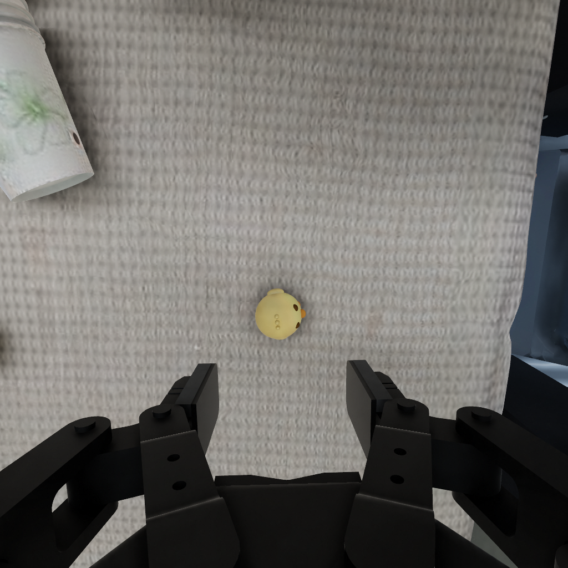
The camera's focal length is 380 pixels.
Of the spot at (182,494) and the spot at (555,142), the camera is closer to the spot at (182,494).
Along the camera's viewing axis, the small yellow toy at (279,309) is 25.8 cm out.
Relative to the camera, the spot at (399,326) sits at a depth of 29.6 cm.
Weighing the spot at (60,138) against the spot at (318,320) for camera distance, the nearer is the spot at (60,138).
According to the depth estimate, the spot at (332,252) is 28.5 cm from the camera.
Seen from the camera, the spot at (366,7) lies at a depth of 25.5 cm.
